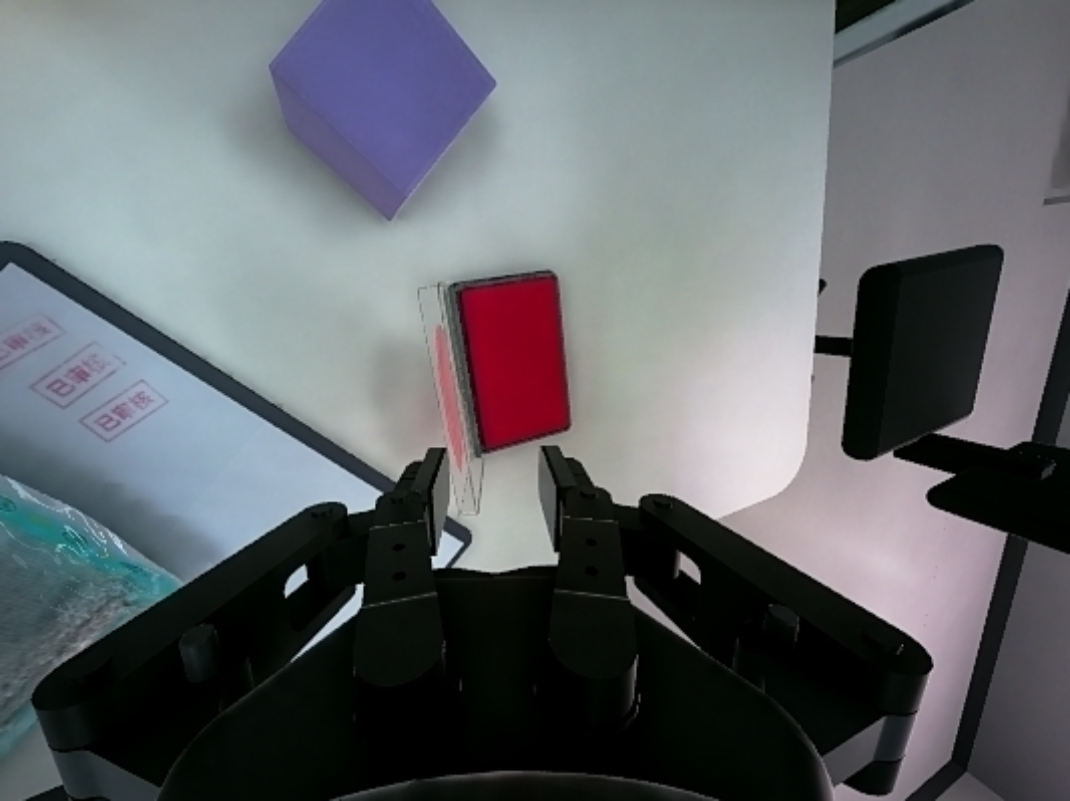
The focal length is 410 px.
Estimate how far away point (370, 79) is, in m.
0.17
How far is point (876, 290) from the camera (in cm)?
84.1
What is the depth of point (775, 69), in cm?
32.7
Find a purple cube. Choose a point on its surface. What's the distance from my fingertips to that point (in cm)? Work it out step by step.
Where the fingertips would meet: pixel (494, 478), depth ≈ 15.2 cm
Purple cube: pixel (412, 99), depth ≈ 18.1 cm
Forward = object depth - fingertip depth = 18.1 - 15.2 = 2.9 cm
Right of the fingertips ≈ -3.7 cm
Down from the fingertips ≈ -16.1 cm
Straight-line distance = √(forward² + right² + down²) = √(2.9² + (-3.7)² + (-16.1)²) = 16.8 cm
